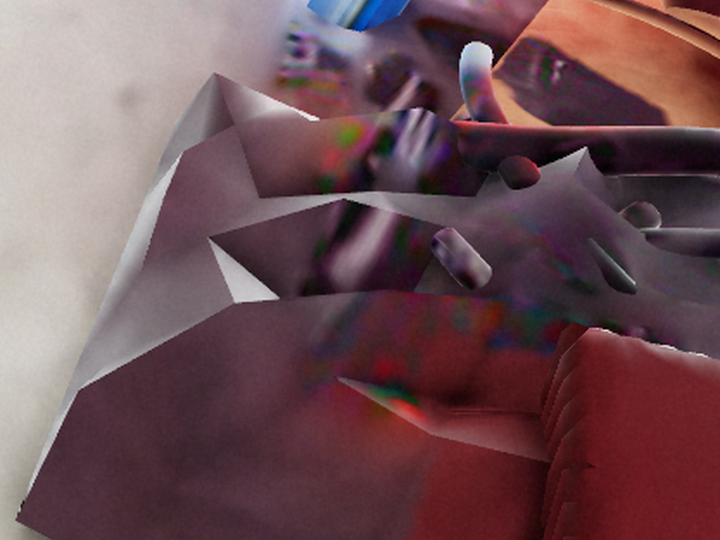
**Question:** Please report the distance between the lens and the surface at (208, 459).
**Answer:** 17.3 centimetres

**Question:** The surface at (675, 371): less than 33 centimetres from camera?
**Answer:** yes

**Question:** From where the camera stands, is the surface at (442, 382) or the surface at (168, 373) closer?
**Answer:** the surface at (168, 373)

**Question:** The surface at (213, 178) and the surface at (166, 290): which of them is farther from the lens?
**Answer:** the surface at (213, 178)

